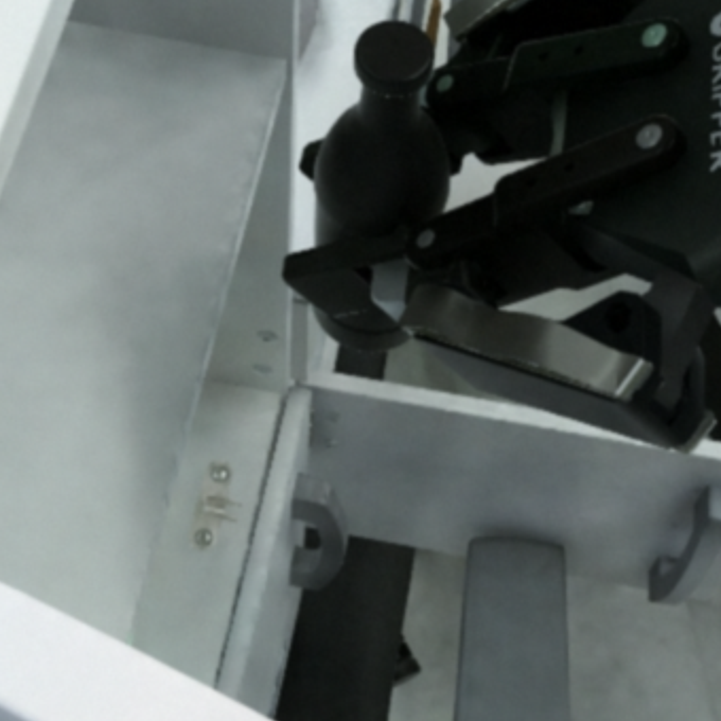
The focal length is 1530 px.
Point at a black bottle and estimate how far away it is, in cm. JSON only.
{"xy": [387, 141], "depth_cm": 33.5}
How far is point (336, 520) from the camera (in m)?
0.73
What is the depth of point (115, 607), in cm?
40.0
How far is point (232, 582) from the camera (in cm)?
65.9
